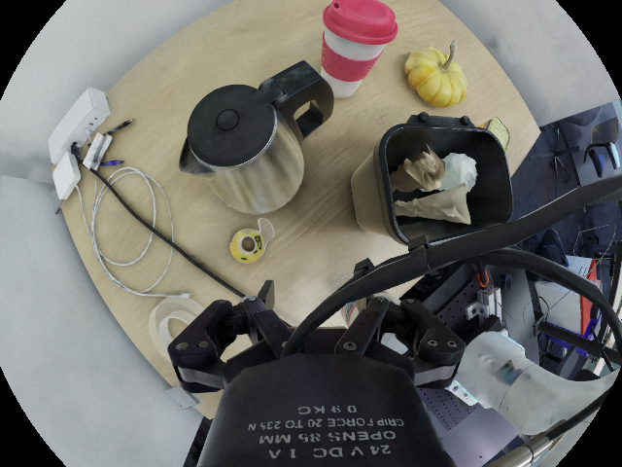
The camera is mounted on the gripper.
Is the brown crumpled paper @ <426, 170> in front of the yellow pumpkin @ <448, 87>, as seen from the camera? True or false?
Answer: True
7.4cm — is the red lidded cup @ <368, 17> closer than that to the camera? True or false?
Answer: False
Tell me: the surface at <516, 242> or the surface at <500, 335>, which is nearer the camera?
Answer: The surface at <516, 242>
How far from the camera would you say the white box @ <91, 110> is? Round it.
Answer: Around 27cm
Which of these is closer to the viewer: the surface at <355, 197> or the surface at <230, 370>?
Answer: The surface at <230, 370>
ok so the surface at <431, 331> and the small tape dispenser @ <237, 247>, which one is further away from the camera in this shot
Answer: The small tape dispenser @ <237, 247>
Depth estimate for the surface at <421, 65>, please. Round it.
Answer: Around 32cm
